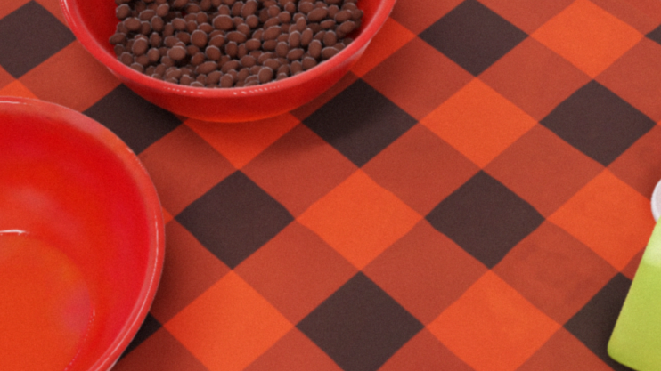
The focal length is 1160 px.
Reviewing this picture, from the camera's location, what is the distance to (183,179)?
548 millimetres

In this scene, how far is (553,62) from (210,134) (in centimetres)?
17.6

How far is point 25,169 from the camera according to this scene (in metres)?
0.53

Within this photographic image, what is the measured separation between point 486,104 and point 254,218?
12.9cm

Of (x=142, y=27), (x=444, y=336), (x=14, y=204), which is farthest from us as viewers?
(x=142, y=27)

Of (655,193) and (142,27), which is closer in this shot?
(655,193)

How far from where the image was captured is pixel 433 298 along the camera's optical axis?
0.51m

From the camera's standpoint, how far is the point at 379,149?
21.84 inches

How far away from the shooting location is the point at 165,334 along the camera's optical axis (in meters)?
0.50

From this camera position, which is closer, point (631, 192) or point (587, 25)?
point (631, 192)

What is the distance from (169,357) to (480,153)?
0.576ft

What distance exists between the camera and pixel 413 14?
0.60 m

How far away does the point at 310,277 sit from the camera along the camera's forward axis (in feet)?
1.70

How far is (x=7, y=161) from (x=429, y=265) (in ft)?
0.65

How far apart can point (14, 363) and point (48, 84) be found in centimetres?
15.4

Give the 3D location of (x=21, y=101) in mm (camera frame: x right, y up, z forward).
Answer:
(-135, 37, 505)

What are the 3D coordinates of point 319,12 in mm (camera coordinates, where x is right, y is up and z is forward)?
(-5, 85, 566)

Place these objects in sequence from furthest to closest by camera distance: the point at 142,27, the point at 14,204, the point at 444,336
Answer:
the point at 142,27 > the point at 14,204 > the point at 444,336

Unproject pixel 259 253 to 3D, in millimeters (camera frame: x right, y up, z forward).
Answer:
(-32, -31, 524)

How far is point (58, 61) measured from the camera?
590 mm

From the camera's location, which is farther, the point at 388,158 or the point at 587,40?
the point at 587,40

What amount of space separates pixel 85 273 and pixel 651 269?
246mm

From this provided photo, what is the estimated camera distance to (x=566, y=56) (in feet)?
1.92
